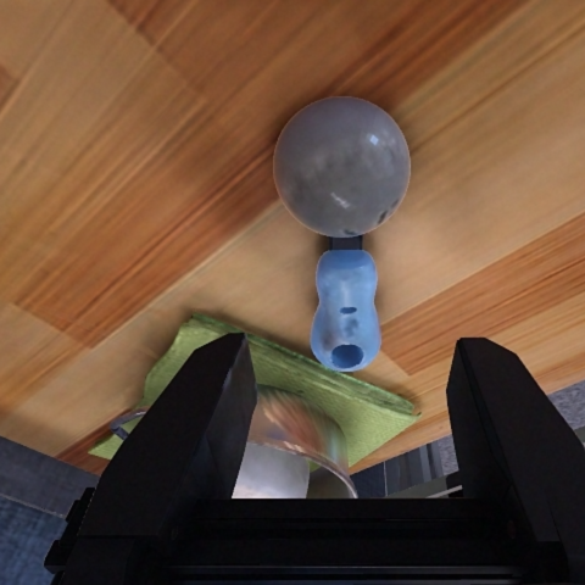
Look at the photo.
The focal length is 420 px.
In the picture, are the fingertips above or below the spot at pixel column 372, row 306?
Below.
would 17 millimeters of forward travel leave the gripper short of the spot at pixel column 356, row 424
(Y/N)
Y.
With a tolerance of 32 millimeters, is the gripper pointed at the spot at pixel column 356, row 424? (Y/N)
N.
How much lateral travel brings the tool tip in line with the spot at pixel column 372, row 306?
Right: 7 millimeters.
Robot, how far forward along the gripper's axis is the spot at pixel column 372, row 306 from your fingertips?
About 27 millimeters.
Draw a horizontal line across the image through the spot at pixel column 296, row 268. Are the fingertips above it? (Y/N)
N.
